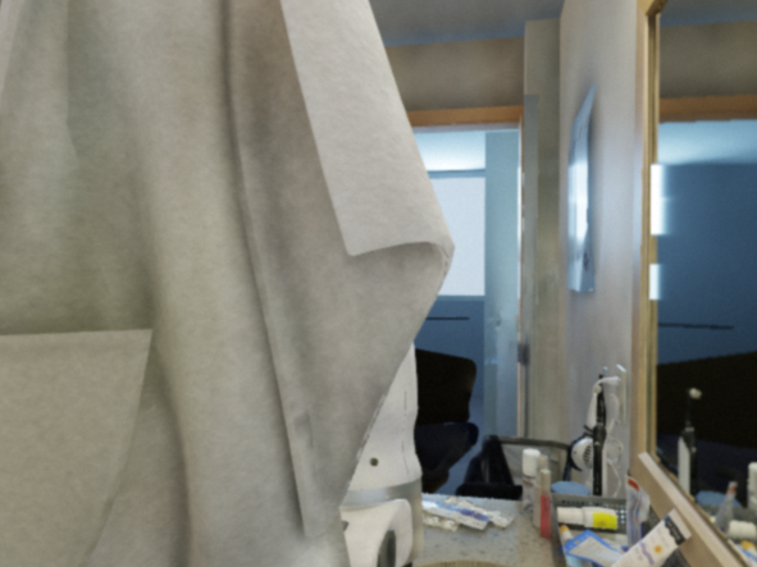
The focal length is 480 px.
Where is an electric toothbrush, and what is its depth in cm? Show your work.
Pixel: (602, 460)
Endpoints: (598, 426), (598, 496)
Span in pixels = 496 − 426 = 70 px
True span ≈ 12.8 cm
Depth = focal length × true span / span in pixels = 480 × 12.8 / 70 = 87.8 cm
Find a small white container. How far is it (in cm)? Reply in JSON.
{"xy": [600, 515], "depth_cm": 83.8}
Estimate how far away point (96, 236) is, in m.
0.17
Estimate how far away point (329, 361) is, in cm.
18.7
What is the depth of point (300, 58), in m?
0.12
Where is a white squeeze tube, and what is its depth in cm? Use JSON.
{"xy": [652, 557], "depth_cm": 65.1}
